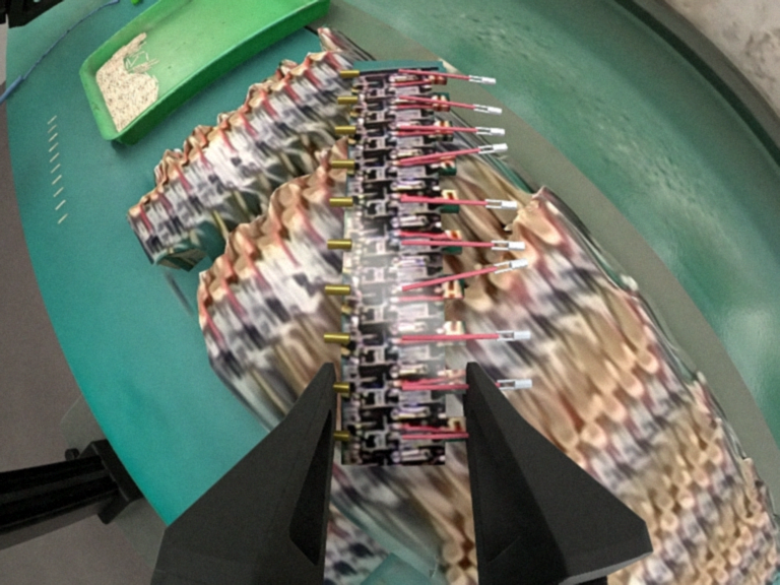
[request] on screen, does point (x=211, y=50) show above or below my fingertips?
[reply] In the photo, point (x=211, y=50) is above the fingertips.
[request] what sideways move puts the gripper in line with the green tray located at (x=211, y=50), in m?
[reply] It's 0.151 m left.
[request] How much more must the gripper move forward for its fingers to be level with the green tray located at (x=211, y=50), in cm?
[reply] Estimated 23.1 cm.
